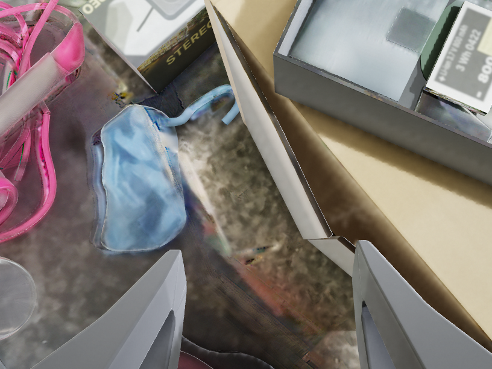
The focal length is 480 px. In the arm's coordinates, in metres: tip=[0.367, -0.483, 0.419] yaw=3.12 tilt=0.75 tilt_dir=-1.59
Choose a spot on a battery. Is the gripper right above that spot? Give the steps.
Battery: at (487, 59)
Spot straight below the gripper: (278, 245)
Gap right in the picture ≈ 0.106 m
Gap up in the picture ≈ 0.095 m
Picture right, in the arm's axes = (cos(yaw), sin(yaw)) = (cos(3.12), sin(3.12)) = (-1.000, 0.022)
Picture up, in the arm's axes = (-sin(yaw), cos(yaw)) = (-0.022, -1.000)
Move = gap right · picture right + gap up · picture up = 0.106 · (-1.000, 0.022) + 0.095 · (-0.022, -1.000) = (-0.108, -0.093) m
Target = tip + move = (0.367, -0.483) + (-0.108, -0.093) = (0.259, -0.576) m
Distance to move = √((-0.108)² + (-0.093)²) = 0.143 m
Lined up (within 0.02 m)? 0.143 ≥ 0.02, so no
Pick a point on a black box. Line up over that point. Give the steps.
Black box: at (425, 141)
Spot straight below the gripper: (278, 245)
Gap right in the picture ≈ 0.073 m
Gap up in the picture ≈ 0.054 m
Picture right, in the arm's axes = (cos(yaw), sin(yaw)) = (cos(3.12), sin(3.12)) = (-1.000, 0.022)
Picture up, in the arm's axes = (-sin(yaw), cos(yaw)) = (-0.022, -1.000)
Move = gap right · picture right + gap up · picture up = 0.073 · (-1.000, 0.022) + 0.054 · (-0.022, -1.000) = (-0.074, -0.052) m
Target = tip + move = (0.367, -0.483) + (-0.074, -0.052) = (0.293, -0.535) m
Distance to move = √((-0.074)² + (-0.052)²) = 0.090 m
Lined up to begin with (within 0.02 m)? 0.090 ≥ 0.02, so no
